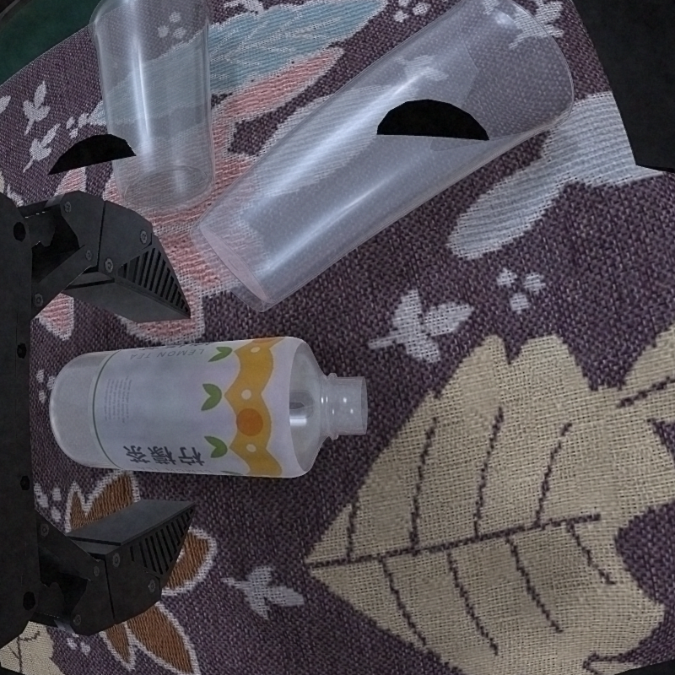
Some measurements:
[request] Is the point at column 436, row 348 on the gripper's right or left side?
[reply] Looks like right.
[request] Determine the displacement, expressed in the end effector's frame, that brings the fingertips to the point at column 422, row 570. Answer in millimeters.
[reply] Shift 121 mm to the right, 86 mm down and 30 mm forward.
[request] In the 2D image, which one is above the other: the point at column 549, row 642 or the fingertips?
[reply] The fingertips appear above the point at column 549, row 642 in the 2D image.
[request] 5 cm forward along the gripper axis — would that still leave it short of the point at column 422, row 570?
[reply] Nope.
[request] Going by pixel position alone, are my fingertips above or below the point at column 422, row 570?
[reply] In the 2D image, the fingertips are above the point at column 422, row 570.
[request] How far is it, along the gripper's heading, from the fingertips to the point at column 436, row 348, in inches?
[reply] Roughly 1.1 in.
